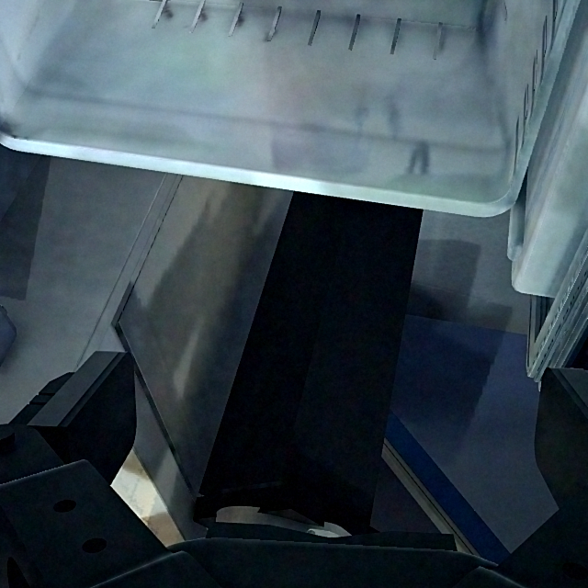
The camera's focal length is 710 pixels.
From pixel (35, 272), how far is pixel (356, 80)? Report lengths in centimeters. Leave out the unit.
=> 26
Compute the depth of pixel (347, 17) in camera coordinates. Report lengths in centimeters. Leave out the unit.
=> 49
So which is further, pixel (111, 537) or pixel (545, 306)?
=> pixel (545, 306)
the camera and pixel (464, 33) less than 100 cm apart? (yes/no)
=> yes
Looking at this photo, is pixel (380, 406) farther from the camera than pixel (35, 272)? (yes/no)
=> yes
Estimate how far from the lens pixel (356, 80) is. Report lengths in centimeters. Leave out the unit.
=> 46
